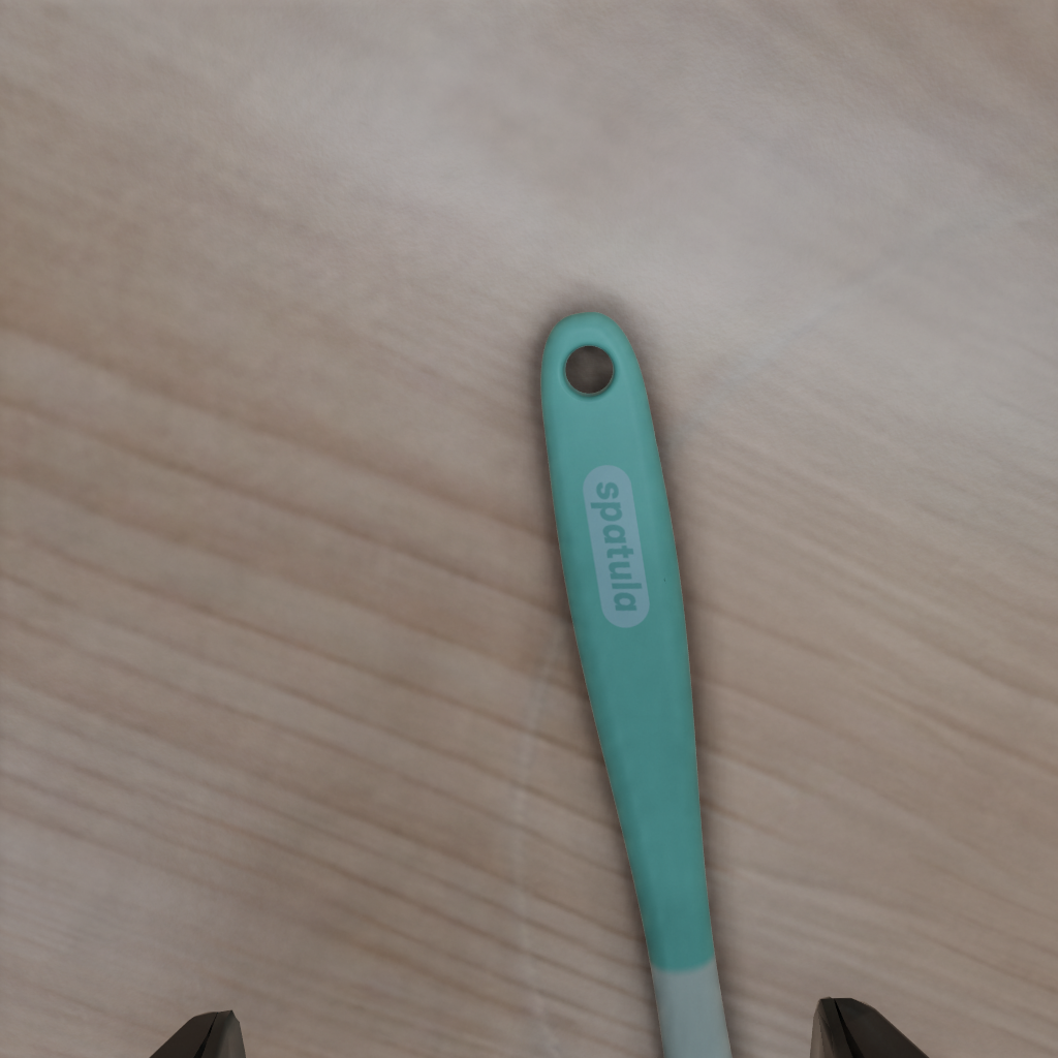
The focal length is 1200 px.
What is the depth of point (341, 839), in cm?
19.5
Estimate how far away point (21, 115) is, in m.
0.175
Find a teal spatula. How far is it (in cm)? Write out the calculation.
Location: (631, 574)
Edge pixels: (589, 695), (691, 679)
Size in the image = sqrt((691 - 589)**2 + (695 - 679)**2) = 103 px
Physical size ~ 1.6 cm
Depth = focal length * physical size / size in the image = 1200 * 1.6 / 103 = 18.6 cm
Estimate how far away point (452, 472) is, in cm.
18.4
